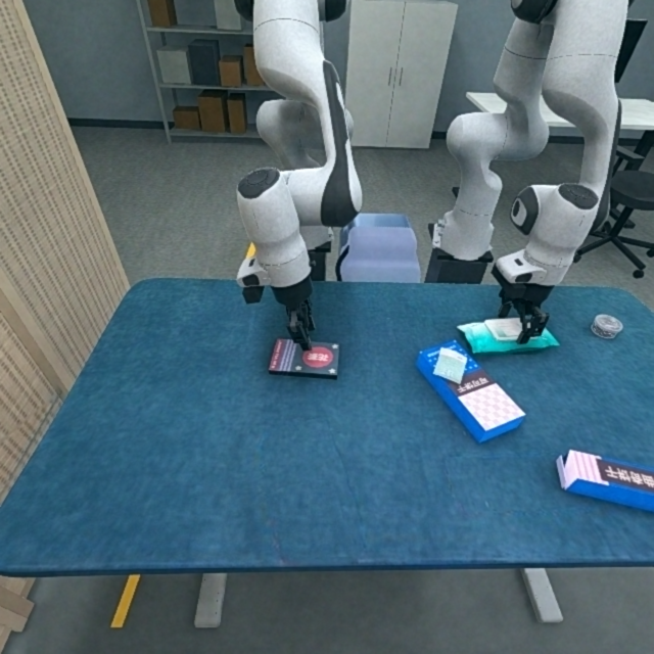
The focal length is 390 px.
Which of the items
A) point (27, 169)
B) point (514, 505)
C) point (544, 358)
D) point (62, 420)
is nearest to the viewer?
point (514, 505)

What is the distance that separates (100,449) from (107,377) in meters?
0.17

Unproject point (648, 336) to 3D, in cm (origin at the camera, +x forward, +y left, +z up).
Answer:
(98.4, -80.8, -2.4)

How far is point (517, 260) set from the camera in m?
0.79

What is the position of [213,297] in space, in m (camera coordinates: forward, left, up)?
(1.029, 0.300, 0.077)

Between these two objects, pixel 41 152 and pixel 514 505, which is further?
pixel 41 152

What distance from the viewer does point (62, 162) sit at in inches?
46.27

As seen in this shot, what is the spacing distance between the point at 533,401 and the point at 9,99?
4.697ft

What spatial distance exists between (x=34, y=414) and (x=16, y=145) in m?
0.73

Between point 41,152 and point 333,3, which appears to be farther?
point 41,152

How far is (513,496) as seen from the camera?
0.67 metres

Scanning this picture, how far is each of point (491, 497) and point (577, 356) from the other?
0.46m

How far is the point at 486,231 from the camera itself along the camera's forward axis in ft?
3.82

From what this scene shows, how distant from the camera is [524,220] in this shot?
2.542 ft

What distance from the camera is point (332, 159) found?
634 mm

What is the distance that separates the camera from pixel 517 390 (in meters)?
0.84

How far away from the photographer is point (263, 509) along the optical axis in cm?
63.6
